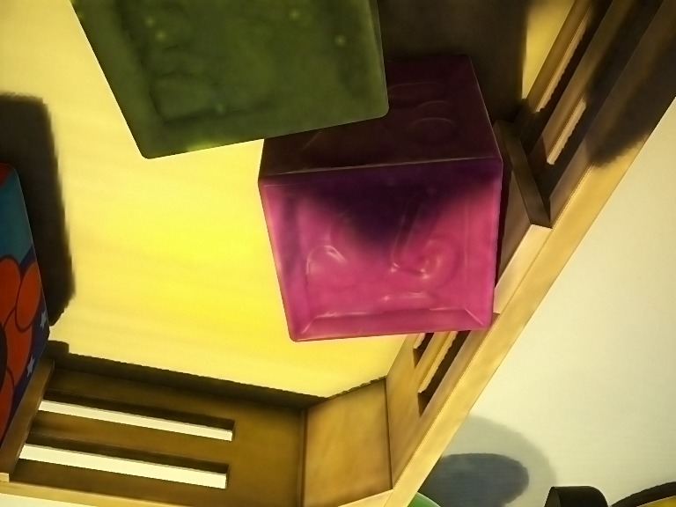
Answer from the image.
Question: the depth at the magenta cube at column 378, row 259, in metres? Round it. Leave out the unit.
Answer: 0.17

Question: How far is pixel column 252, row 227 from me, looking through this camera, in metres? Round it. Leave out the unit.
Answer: 0.23

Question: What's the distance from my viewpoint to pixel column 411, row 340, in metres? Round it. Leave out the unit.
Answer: 0.26

